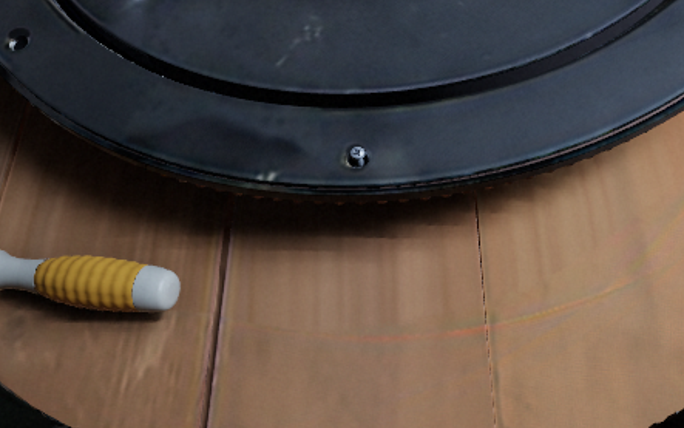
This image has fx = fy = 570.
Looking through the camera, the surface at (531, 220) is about 20cm away.
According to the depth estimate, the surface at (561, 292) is 19cm from the camera.
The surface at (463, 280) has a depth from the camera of 20cm.
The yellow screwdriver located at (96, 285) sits 20cm from the camera.
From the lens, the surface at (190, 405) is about 19cm away.
